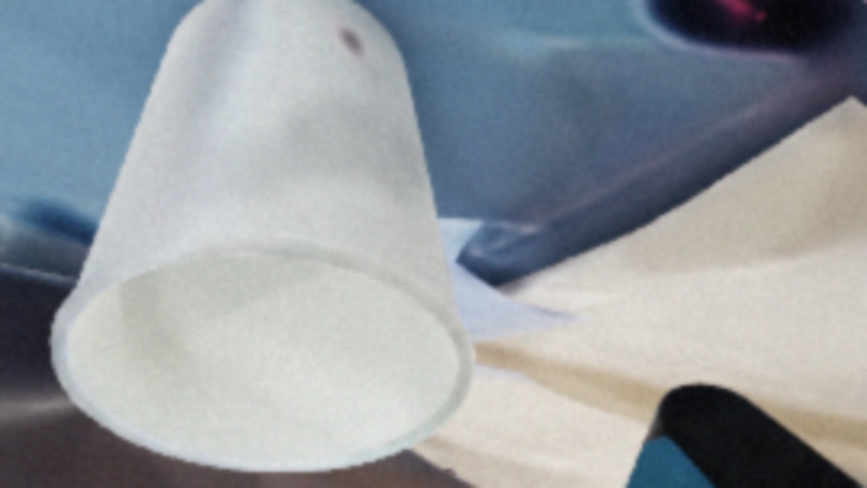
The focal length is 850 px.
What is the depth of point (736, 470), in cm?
10.7
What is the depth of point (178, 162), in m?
0.13
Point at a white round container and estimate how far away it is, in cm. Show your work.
Location: (271, 309)
Opposite edges: (216, 465), (393, 39)
Apparent size = √((393 - 216)² + (465 - 39)²) = 461 px
Actual size ≈ 9.3 cm
Depth = focal length × actual size / apparent size = 850 × 9.3 / 461 = 17.1 cm
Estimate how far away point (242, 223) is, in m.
0.12
